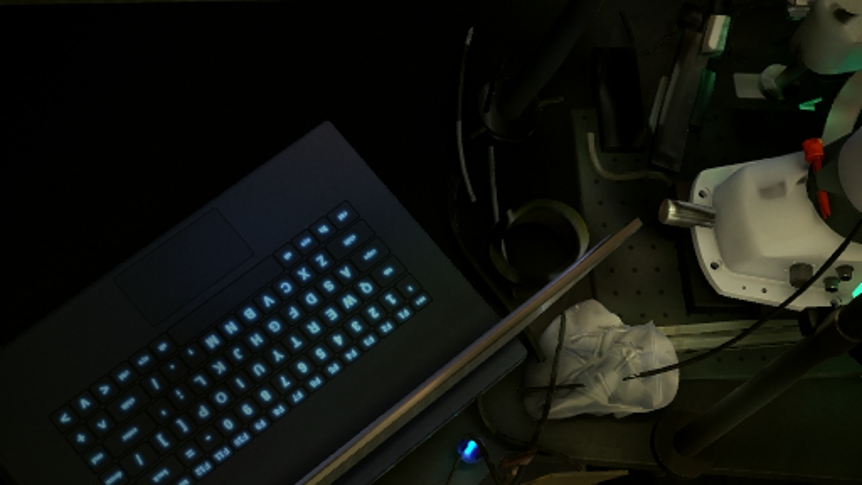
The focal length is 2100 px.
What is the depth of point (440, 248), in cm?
212.1
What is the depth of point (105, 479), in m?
1.91
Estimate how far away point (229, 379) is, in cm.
197.9
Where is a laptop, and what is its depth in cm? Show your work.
Location: (271, 277)
Edge pixels: (215, 198), (399, 461)
Apparent size = √((399 - 215)² + (461 - 198)²) = 321 px
Physical size ≈ 31.3 cm
Depth = focal length × physical size / apparent size = 2100 × 31.3 / 321 = 204.8 cm
